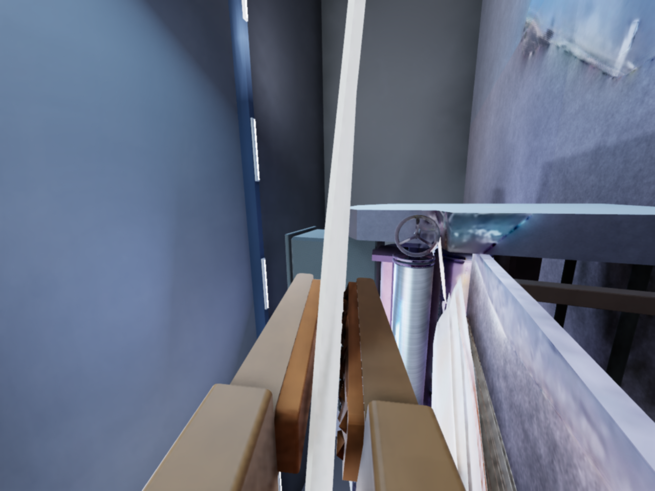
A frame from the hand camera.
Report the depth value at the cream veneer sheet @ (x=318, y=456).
4.6 cm.
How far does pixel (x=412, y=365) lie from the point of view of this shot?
129.0 cm.
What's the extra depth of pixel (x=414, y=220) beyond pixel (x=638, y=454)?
92.5 cm.
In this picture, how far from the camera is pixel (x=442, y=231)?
104.6 cm.
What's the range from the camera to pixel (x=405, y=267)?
118.8 cm.
